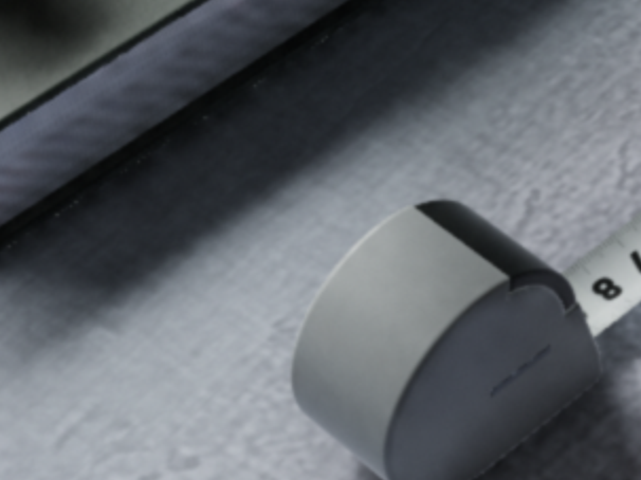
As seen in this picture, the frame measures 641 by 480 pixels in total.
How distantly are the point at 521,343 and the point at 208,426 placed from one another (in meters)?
0.067

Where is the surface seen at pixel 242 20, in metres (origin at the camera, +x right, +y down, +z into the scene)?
(-0.017, -0.047, 0.521)

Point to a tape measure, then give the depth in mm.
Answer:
[407,339], 420 mm

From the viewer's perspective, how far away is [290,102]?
0.526 m

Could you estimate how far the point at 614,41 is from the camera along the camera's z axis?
53.3 centimetres

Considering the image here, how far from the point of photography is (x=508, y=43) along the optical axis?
53.4cm

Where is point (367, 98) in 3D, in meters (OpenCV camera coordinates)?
(0.010, -0.030, 0.526)

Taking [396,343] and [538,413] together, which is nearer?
[396,343]

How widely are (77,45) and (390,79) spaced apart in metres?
0.073

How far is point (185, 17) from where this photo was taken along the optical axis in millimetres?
508

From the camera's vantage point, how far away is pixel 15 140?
492mm

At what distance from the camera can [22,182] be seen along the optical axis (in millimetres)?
501

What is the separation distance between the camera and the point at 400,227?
43.3 centimetres

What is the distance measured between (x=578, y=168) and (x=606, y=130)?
0.041 feet

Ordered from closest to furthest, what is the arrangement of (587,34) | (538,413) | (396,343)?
(396,343)
(538,413)
(587,34)

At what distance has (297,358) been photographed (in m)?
0.436

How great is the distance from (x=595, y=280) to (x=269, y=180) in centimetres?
7.4

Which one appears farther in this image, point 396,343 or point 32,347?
point 32,347
